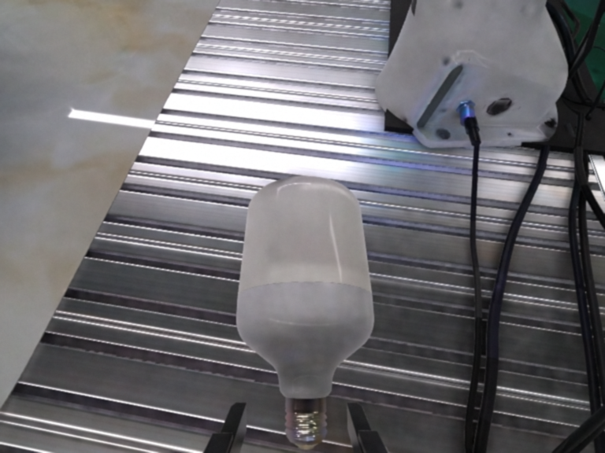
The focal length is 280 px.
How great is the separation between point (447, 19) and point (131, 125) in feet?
1.197

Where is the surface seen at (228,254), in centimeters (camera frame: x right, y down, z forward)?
(-7.4, 2.8, 27.7)

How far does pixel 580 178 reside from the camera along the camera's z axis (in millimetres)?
293

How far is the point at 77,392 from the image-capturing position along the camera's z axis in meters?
0.224

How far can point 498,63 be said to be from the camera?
26.3 cm

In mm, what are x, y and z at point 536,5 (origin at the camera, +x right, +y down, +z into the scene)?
(198, -188, 234)

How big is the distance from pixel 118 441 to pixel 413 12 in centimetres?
46.2

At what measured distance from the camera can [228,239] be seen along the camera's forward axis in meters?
0.292

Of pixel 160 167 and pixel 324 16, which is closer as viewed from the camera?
pixel 160 167

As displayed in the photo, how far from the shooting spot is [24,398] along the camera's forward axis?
0.223m

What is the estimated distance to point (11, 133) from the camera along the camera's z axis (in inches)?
13.51

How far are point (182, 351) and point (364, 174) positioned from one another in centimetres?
25.4

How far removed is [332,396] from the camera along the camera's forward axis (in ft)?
0.728

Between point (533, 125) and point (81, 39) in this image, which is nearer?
point (533, 125)

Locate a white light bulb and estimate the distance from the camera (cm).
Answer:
(290, 281), 16.3 cm

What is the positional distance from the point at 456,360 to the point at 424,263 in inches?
3.53

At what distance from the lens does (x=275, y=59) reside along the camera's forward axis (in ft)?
1.326

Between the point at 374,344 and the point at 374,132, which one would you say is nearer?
the point at 374,344
